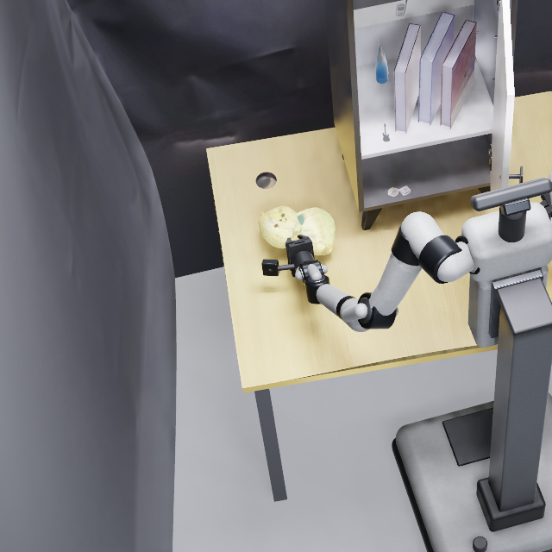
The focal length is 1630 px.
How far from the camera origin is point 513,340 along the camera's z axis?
3681 millimetres

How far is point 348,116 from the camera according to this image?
4080 millimetres

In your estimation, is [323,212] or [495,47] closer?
[495,47]

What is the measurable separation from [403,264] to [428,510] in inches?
41.55

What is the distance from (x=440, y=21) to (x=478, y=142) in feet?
1.506

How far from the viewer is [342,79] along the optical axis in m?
4.047

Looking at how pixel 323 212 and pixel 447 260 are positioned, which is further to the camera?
pixel 323 212

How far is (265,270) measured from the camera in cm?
426.9

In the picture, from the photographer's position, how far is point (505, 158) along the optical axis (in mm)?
3668

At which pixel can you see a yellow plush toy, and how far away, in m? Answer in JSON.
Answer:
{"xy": [280, 220], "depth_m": 4.336}

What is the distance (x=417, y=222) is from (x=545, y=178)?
1.064 feet

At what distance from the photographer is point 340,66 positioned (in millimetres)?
4045

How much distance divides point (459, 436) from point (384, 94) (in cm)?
104.2

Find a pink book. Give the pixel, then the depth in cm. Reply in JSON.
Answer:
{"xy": [454, 79], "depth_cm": 403.9}

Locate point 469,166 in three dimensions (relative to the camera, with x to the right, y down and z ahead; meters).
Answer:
(0.518, -0.292, 4.355)

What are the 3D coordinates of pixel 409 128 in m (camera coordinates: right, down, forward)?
(0.343, -0.381, 4.190)

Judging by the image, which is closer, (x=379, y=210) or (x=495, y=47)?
(x=495, y=47)

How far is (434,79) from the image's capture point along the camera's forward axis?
4059 mm

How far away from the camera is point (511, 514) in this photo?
174.33 inches
